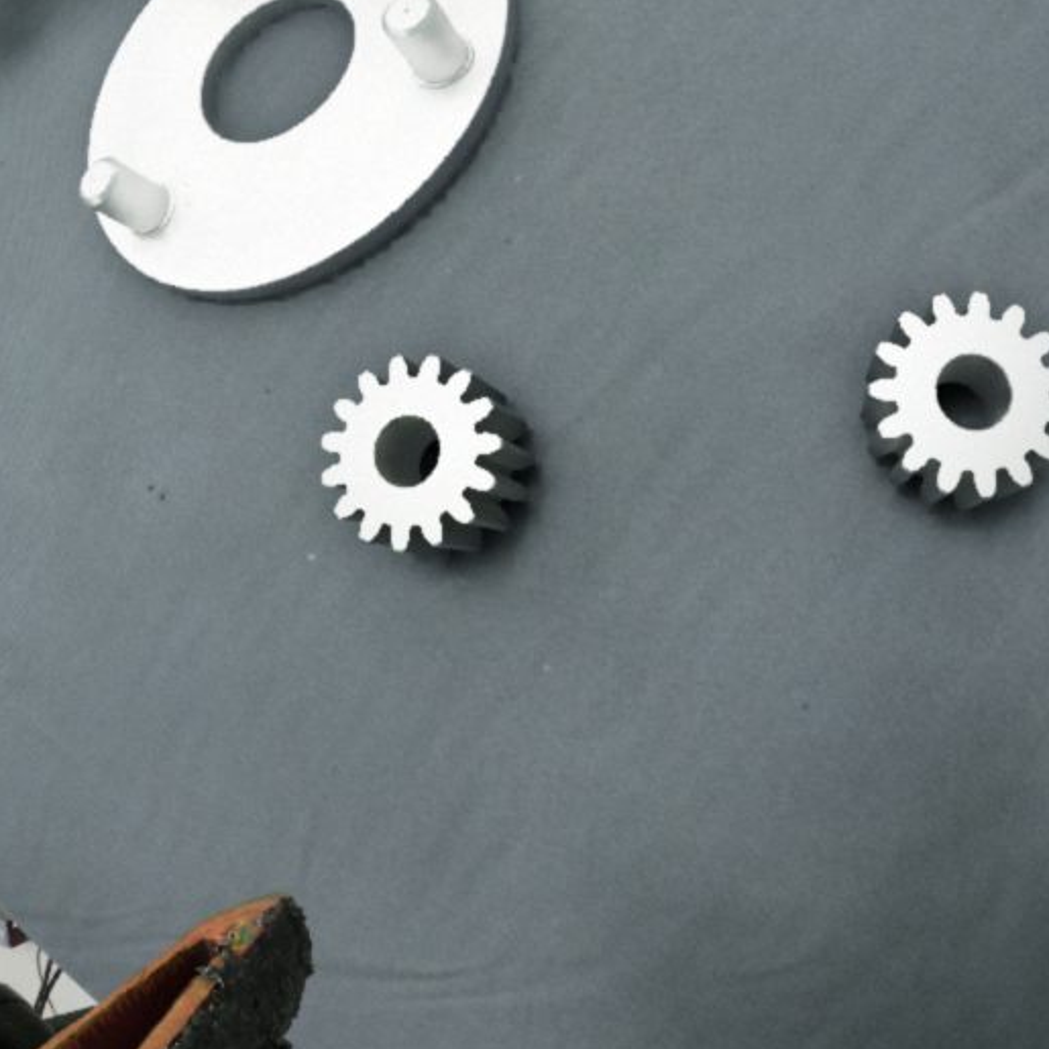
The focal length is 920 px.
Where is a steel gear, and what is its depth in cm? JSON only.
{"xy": [473, 428], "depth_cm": 18.5}
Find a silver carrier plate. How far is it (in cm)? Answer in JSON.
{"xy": [168, 204], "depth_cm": 21.3}
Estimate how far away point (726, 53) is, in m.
0.20
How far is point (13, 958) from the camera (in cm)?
127.8
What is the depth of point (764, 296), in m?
0.20
